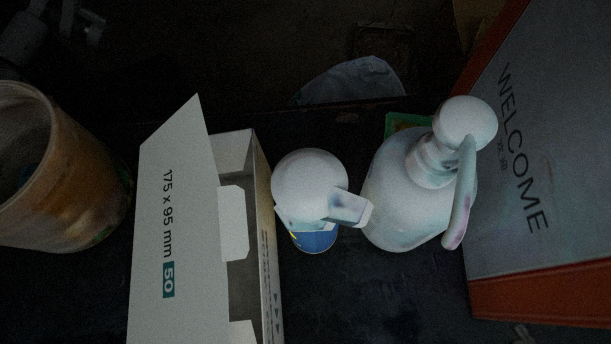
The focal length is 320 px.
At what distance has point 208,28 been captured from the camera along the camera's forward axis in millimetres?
1547

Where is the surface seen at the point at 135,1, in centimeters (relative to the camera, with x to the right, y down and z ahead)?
(-86.8, -87.3, 164.0)

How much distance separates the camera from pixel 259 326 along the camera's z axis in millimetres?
327

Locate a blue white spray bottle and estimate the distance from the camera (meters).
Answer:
[299,202], 0.210 meters

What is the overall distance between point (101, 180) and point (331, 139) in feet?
0.847

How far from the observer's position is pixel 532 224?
22.5cm

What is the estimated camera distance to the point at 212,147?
0.289 meters

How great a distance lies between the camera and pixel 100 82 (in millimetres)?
864

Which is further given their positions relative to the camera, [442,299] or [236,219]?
[442,299]

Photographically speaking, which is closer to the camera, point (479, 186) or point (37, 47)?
point (479, 186)

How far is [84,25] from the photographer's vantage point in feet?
1.600

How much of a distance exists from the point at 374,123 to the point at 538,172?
21.8cm

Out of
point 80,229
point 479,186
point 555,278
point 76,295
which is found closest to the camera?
point 555,278

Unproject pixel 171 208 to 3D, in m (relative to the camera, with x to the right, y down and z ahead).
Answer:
(-0.101, 0.028, 0.242)

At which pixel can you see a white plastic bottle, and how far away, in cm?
(436, 195), 23.0 cm

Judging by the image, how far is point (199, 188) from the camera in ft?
0.752

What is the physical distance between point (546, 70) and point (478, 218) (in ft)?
0.492

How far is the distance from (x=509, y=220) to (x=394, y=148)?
0.108 m

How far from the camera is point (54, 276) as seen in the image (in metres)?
0.357
